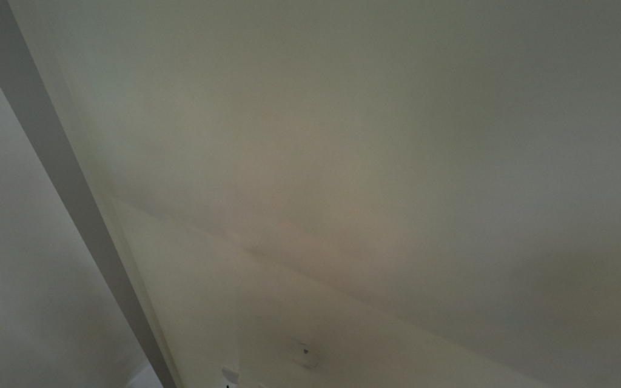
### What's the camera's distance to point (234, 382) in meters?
0.340

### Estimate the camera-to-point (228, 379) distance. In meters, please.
0.343

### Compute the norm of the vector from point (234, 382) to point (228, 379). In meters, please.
0.010

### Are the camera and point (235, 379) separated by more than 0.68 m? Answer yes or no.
No.

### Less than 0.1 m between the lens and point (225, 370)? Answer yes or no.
No.

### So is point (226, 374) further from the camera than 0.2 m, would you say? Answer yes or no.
Yes.

